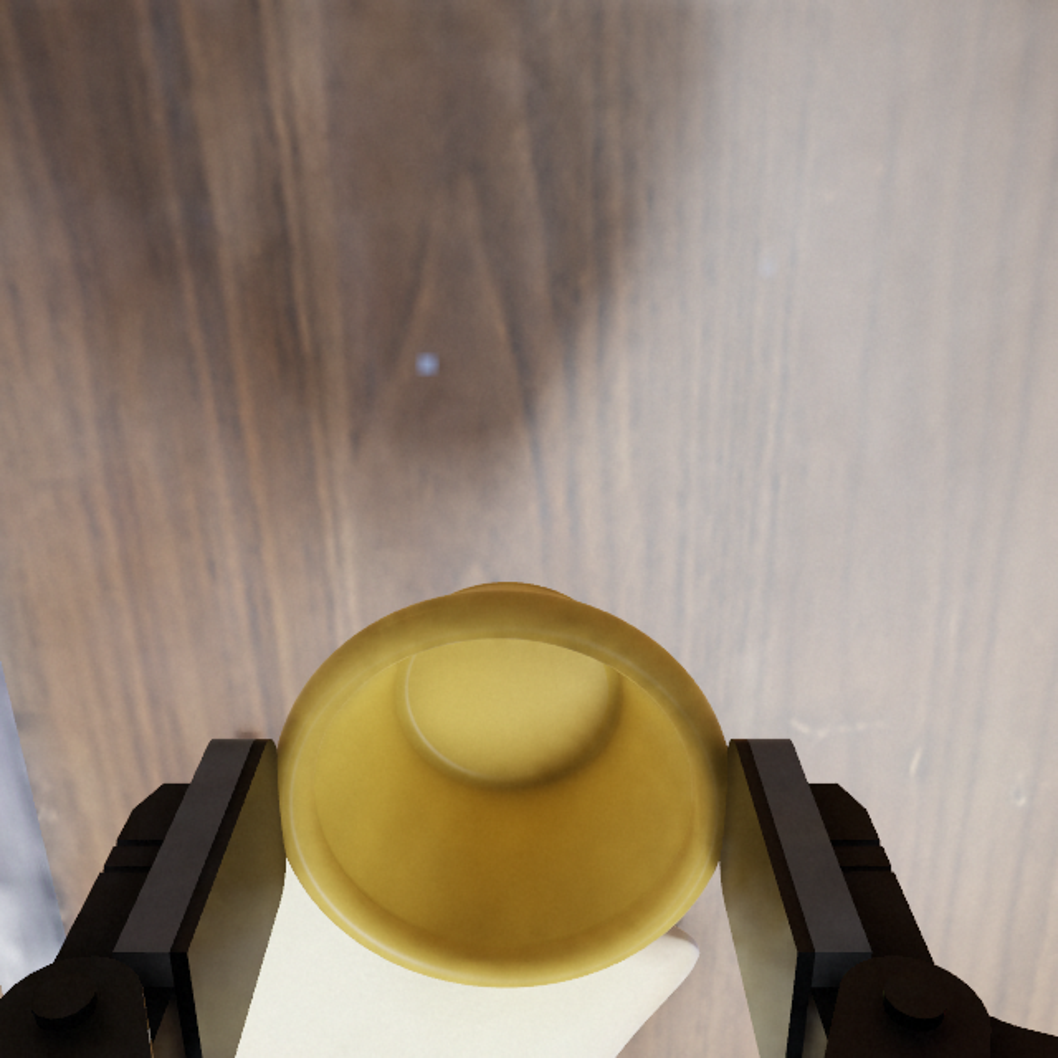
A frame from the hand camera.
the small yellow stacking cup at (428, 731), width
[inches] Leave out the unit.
2.1

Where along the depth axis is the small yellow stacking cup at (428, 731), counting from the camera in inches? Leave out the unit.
6.7

